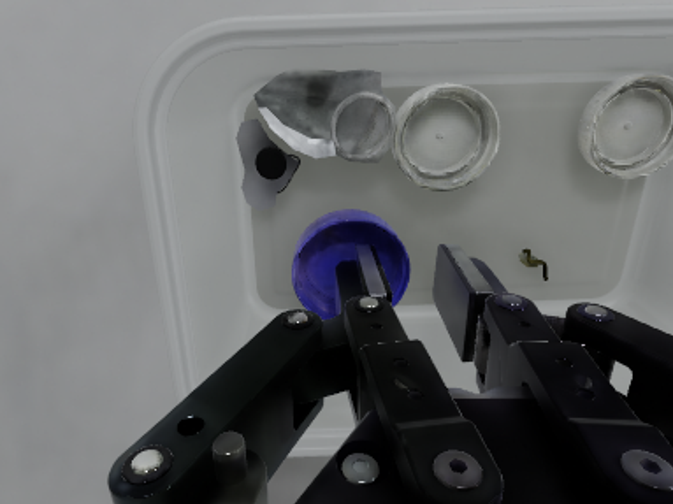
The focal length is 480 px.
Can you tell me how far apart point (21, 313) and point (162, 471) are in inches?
5.36

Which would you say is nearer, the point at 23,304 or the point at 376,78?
the point at 376,78

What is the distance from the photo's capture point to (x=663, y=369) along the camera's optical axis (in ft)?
0.33

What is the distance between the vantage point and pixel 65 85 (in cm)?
14.4

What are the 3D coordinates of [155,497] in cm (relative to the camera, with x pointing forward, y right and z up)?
(7.1, -2.7, -3.6)

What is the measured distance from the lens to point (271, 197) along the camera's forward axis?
0.16 m

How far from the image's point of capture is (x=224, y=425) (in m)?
0.08

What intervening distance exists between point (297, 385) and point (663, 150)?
0.14 metres

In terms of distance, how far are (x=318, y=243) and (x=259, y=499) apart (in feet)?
0.32

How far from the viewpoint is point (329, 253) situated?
0.558 feet

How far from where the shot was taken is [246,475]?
0.08 metres

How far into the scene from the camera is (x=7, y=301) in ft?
0.56

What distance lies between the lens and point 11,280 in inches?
6.64

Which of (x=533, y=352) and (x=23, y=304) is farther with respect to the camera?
(x=23, y=304)

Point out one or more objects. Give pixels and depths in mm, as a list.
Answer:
- small white cap (436,158): 160 mm
- grey packaging scrap (355,115): 141 mm

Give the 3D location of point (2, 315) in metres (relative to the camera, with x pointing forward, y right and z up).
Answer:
(0.174, -0.125, -0.023)

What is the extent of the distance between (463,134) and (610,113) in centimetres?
4.7

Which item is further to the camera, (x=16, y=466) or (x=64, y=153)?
(x=16, y=466)
